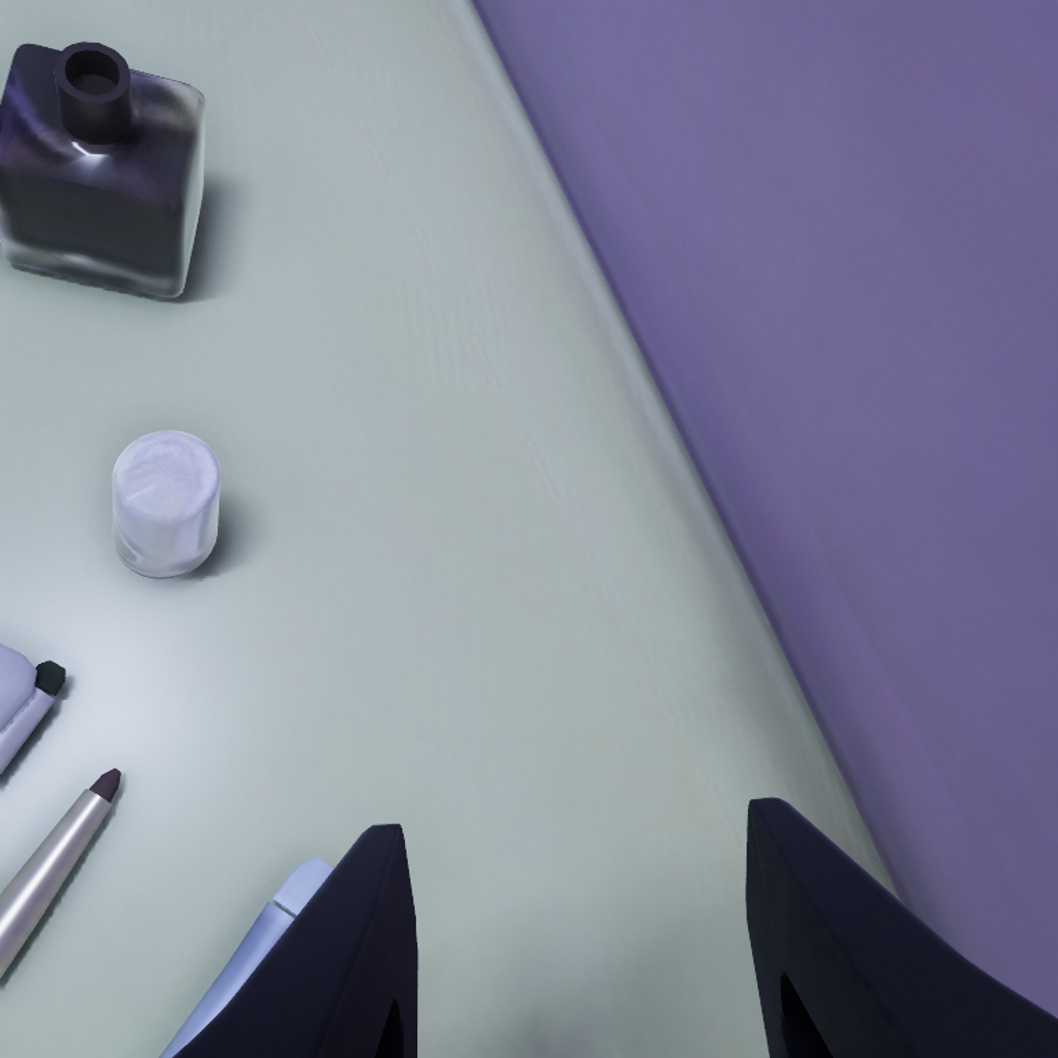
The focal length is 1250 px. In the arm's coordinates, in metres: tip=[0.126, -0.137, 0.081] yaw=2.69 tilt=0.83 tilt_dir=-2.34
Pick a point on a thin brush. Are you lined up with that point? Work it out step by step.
Thin brush: at (51, 679)
Spot straight below the gripper: (367, 893)
Gap right in the picture ~ -0.051 m
Gap up in the picture ~ 0.036 m
Picture right, in the arm's axes = (cos(yaw), sin(yaw)) = (cos(2.69), sin(2.69)) = (-0.900, 0.436)
Picture up, in the arm's axes = (-sin(yaw), cos(yaw)) = (-0.436, -0.900)
Move = gap right * picture right + gap up * picture up = -0.051 * (-0.900, 0.436) + 0.036 * (-0.436, -0.900) = (0.030, -0.055) m
New position = tip + move = (0.126, -0.137) + (0.030, -0.055) = (0.156, -0.192) m
Length of the move = sqrt(0.030**2 + (-0.055)**2) = 0.063 m
Lined up (within 0.02 m)? 0.063 >= 0.02, so no
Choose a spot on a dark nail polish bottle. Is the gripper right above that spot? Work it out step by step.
Dark nail polish bottle: at (112, 126)
Spot straight below the gripper: (367, 893)
Gap right in the picture ~ -0.043 m
Gap up in the picture ~ 0.119 m
Picture right, in the arm's axes = (cos(yaw), sin(yaw)) = (cos(2.69), sin(2.69)) = (-0.900, 0.436)
Picture up, in the arm's axes = (-sin(yaw), cos(yaw)) = (-0.436, -0.900)
Move = gap right * picture right + gap up * picture up = -0.043 * (-0.900, 0.436) + 0.119 * (-0.436, -0.900) = (-0.013, -0.126) m
New position = tip + move = (0.126, -0.137) + (-0.013, -0.126) = (0.113, -0.263) m
Length of the move = sqrt((-0.013)**2 + (-0.126)**2) = 0.127 m
Lined up (within 0.02 m)? 0.127 >= 0.02, so no
